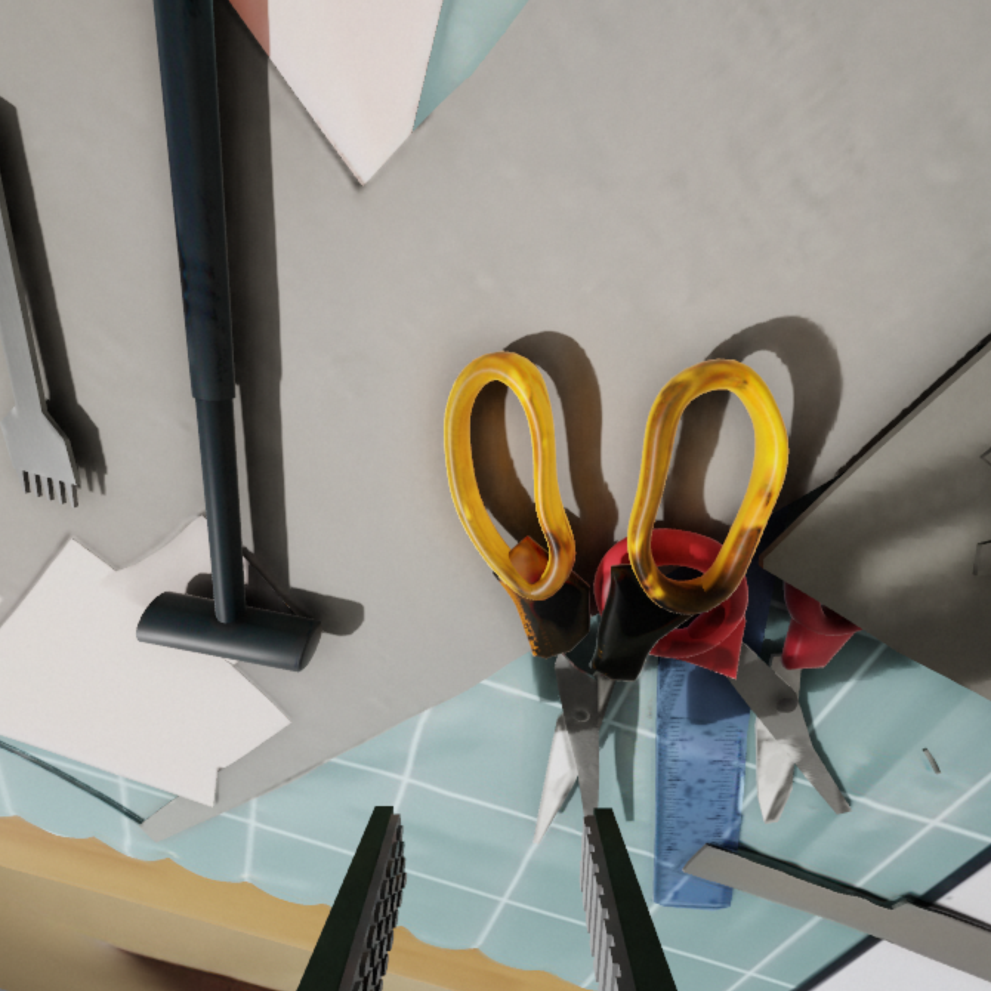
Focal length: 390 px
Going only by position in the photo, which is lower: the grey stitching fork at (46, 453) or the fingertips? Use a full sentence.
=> The fingertips are lower in the photo.
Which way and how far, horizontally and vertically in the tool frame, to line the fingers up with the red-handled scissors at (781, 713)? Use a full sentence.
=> In the end effector's frame, pointing the fingers straight at the red-handled scissors at (781, 713) calls for a shift of 9.0 centimetres to the right and 1.9 centimetres up.
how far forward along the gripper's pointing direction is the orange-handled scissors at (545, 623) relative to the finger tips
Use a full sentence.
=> To be level with the orange-handled scissors at (545, 623), the gripper must still advance 1.5 centimetres.
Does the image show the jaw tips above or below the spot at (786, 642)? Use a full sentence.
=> In the image, the jaw tips are below the spot at (786, 642).
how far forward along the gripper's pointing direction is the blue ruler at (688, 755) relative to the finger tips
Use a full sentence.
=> To be level with the blue ruler at (688, 755), the gripper must still advance 3.5 centimetres.
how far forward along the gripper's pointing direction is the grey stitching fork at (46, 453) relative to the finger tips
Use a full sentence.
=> To be level with the grey stitching fork at (46, 453), the gripper must still advance 3.3 centimetres.
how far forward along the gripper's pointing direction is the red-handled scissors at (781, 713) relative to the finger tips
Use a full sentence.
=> To be level with the red-handled scissors at (781, 713), the gripper must still advance 2.6 centimetres.
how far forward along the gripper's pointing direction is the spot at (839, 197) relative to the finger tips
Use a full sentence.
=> To be level with the spot at (839, 197), the gripper must still advance 1.1 centimetres.
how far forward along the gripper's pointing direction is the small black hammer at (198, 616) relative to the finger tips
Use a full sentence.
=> To be level with the small black hammer at (198, 616), the gripper must still advance 2.8 centimetres.
